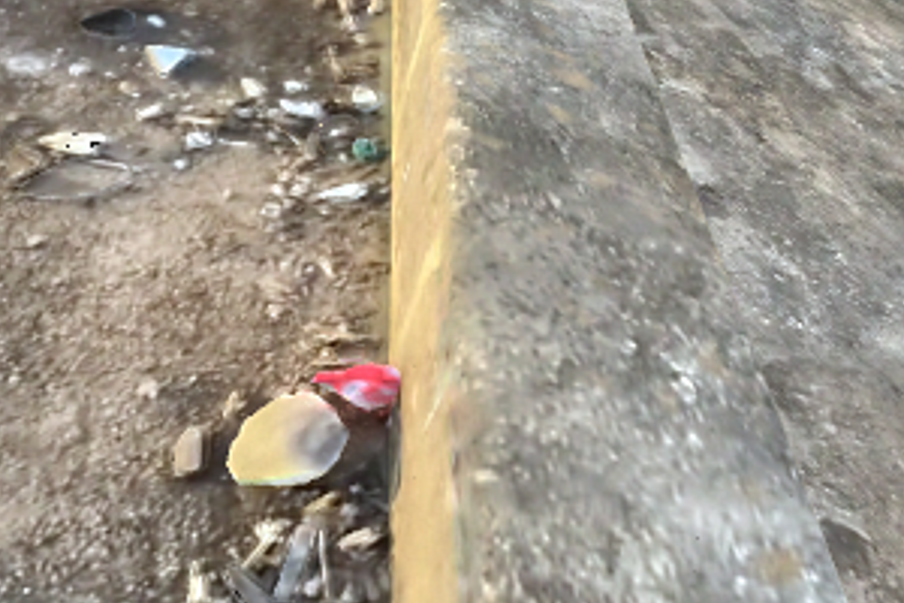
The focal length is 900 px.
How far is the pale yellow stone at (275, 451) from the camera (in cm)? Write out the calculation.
Physical size ≈ 11.2 cm
Opposite edges: (235, 479), (336, 411)
Size in pixels = √((336 - 235)² + (479 - 411)²) = 122 px
Depth = focal length × physical size / size in pixels = 900 × 11.2 / 122 = 82.6 cm
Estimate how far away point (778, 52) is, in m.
1.392
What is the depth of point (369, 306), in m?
1.017
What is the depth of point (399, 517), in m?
0.793
